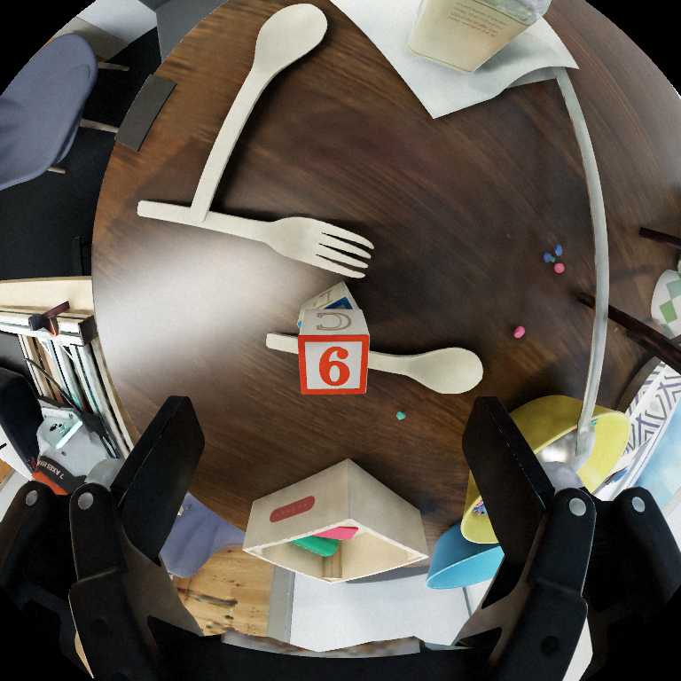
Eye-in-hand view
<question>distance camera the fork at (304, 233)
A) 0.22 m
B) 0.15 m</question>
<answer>B</answer>
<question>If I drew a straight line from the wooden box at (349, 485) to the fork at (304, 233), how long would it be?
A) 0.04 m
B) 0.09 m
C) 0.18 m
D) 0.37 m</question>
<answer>C</answer>
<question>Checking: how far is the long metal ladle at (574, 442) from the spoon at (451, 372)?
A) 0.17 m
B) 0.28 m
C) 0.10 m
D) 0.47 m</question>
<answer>C</answer>
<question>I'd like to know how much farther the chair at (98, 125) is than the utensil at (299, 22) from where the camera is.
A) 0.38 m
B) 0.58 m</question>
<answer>B</answer>
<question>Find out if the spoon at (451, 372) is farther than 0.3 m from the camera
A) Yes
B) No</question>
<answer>B</answer>
